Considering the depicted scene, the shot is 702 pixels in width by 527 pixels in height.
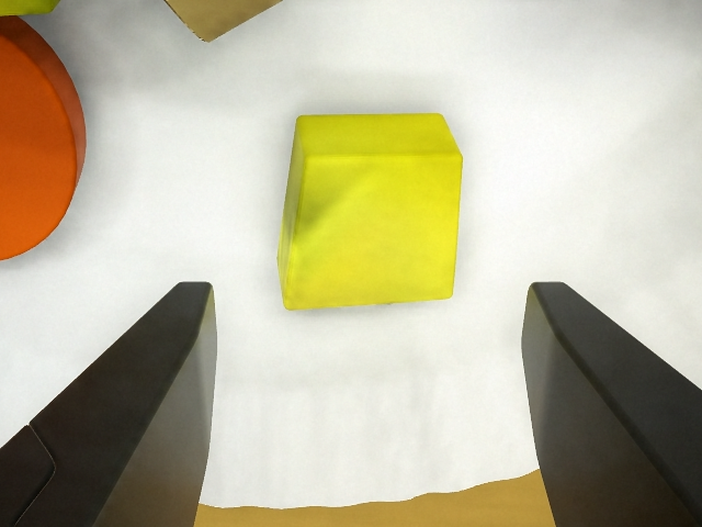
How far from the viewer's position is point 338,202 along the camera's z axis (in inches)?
5.34

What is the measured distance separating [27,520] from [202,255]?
85mm

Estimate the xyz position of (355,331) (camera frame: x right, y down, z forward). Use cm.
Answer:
(0.1, 1.1, 15.7)

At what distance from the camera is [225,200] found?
152 mm

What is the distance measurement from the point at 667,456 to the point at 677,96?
76 mm

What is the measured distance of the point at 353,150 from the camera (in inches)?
5.25

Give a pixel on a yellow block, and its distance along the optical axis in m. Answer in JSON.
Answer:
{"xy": [384, 217], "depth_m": 0.137}

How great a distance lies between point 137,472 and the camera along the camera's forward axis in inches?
3.38

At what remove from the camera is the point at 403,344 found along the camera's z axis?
0.512ft

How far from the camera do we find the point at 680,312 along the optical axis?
14.9 cm

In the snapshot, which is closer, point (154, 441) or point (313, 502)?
point (154, 441)

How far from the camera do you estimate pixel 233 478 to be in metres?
0.161

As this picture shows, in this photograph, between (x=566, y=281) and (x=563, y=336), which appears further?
(x=566, y=281)

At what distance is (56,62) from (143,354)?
0.054m

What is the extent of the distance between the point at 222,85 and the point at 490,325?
55 millimetres

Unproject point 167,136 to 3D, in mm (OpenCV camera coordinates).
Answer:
(-27, -19, 146)

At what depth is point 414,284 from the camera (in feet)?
0.470

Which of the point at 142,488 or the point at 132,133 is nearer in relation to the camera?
the point at 142,488
